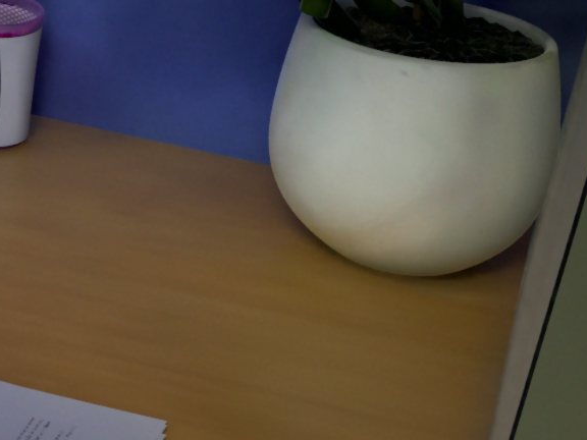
depth to the surface at x=107, y=172: 130 centimetres
the white plant pot at x=454, y=179 z-depth: 113 centimetres
depth reading for the surface at x=398, y=266: 118 centimetres
true distance the surface at x=122, y=48 to the white plant pot at x=454, y=179: 34 centimetres
the surface at x=262, y=393/the surface at x=40, y=19 closer to camera: the surface at x=262, y=393
the surface at x=122, y=48 distance from viewpoint: 136 centimetres
the surface at x=411, y=202 depth (from camera): 113 centimetres
